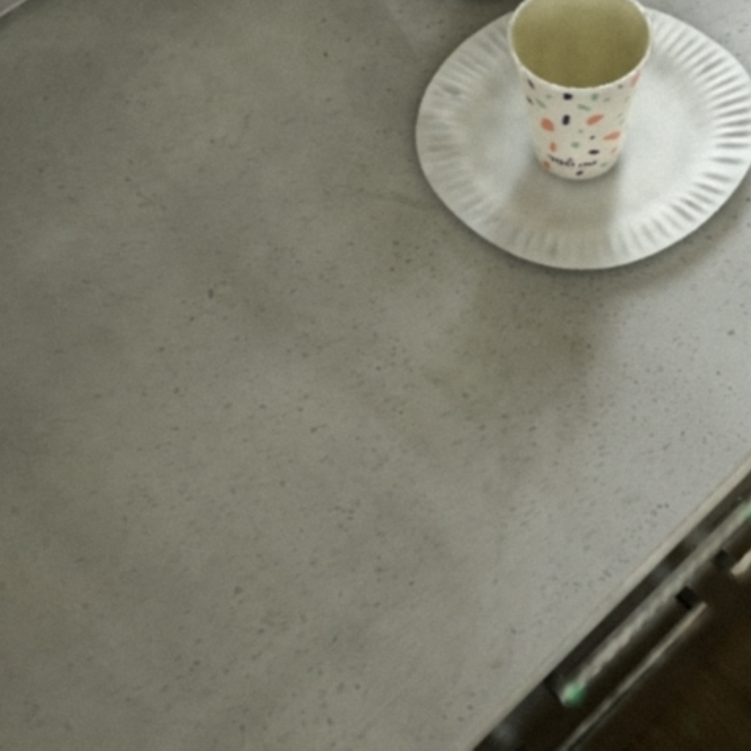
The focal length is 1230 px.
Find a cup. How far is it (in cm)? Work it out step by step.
Pixel: (584, 106)
Opposite edges: (511, 58), (635, 97)
Apparent span = sqrt((635 - 511)^2 + (97 - 58)^2) = 130 px
Actual span: about 8.3 cm
Distance = focal length * actual span / apparent span = 1230 * 8.3 / 130 = 78.5 cm
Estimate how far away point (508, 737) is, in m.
0.83
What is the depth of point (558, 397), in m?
0.74
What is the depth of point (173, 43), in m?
0.92
